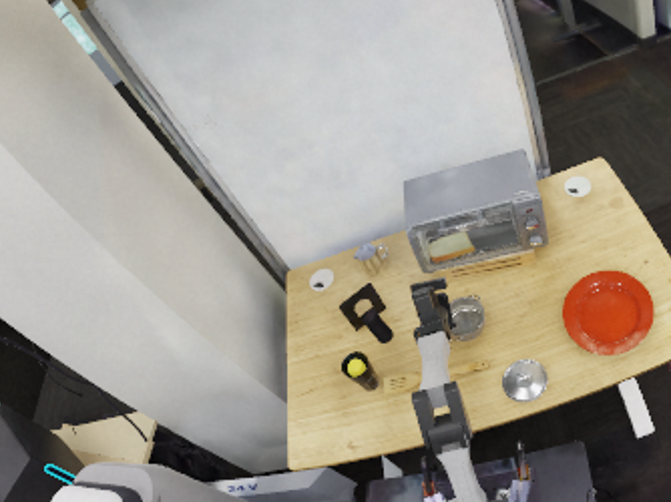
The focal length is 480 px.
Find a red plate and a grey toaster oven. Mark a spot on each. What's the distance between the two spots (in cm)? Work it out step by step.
Red plate: pixel (605, 306), depth ≈ 110.8 cm
Grey toaster oven: pixel (481, 221), depth ≈ 118.3 cm
Gap in the image plane ≈ 42.0 cm
Depth gap = 118.3 - 110.8 = 7.5 cm
Distance = √(gap in the image plane² + depth gap²) = √(42.0² + 7.5²) = 42.7 cm
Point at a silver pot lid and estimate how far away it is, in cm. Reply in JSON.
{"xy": [517, 382], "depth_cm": 110.3}
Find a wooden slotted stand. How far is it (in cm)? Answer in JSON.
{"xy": [495, 262], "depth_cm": 131.7}
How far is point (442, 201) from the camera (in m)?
1.30
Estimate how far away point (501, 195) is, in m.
1.21
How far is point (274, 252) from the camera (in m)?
1.74
